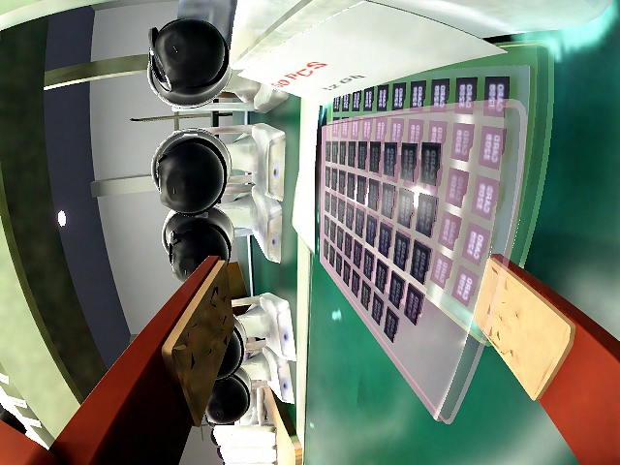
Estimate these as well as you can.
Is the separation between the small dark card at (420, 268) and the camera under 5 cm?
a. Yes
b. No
b.
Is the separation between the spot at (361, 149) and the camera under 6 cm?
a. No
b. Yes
a.
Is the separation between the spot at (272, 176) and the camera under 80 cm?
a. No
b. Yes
b.
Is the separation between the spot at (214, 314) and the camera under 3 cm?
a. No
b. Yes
a.
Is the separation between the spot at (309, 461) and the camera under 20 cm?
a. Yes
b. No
b.
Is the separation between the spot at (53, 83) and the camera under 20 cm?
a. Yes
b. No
b.
